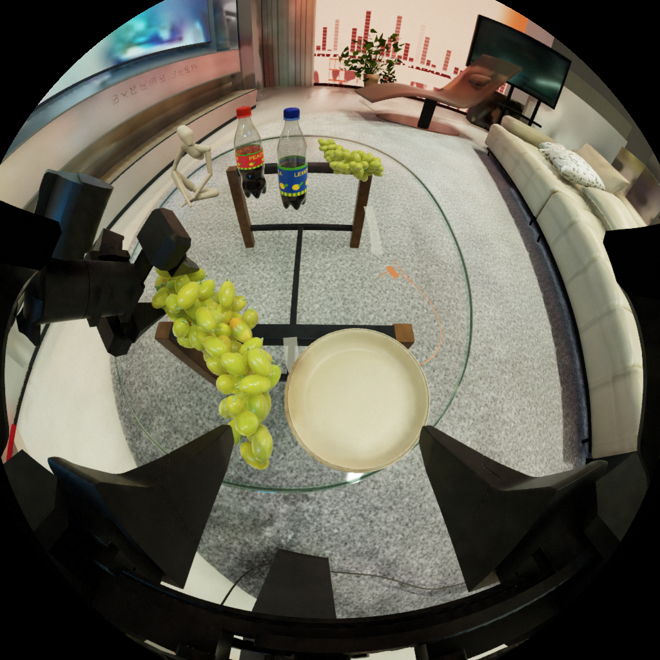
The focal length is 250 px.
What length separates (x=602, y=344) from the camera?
0.61m

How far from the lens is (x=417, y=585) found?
449 mm

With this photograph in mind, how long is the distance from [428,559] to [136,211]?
2.15m

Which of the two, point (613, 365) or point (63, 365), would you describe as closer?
point (613, 365)

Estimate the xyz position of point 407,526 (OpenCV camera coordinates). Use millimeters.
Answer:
(221, 560, 549)

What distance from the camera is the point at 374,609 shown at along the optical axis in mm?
411

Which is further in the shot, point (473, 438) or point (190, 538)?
point (473, 438)

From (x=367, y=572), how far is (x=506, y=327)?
1.01m

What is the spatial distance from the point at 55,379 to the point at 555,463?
2.14m

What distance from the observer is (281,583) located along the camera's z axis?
1.065 ft

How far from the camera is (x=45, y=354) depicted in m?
0.69

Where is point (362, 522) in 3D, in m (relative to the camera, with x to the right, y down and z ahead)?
(0.090, 0.529, 0.557)

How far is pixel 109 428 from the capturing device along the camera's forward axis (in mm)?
610

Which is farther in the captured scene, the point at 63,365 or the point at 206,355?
the point at 63,365

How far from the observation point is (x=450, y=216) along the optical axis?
1164mm

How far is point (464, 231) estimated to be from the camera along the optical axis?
1.12 metres

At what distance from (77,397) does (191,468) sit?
45.15 inches
